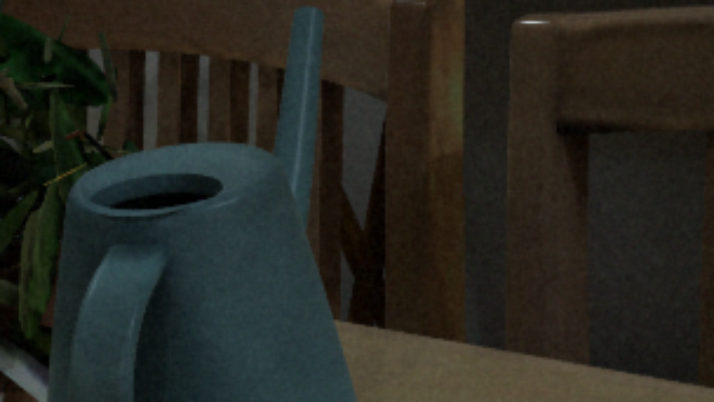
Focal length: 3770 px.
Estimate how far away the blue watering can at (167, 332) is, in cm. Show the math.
True size ≈ 11.1 cm
Edges: (52, 348), (330, 310)
Apparent size = √((330 - 52)² + (348 - 310)²) = 281 px
Distance from the camera = focal length · true size / apparent size = 3770 · 11.1 / 281 = 148.9 cm
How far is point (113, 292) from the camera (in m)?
1.419
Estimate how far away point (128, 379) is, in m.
1.401
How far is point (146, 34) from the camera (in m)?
2.309
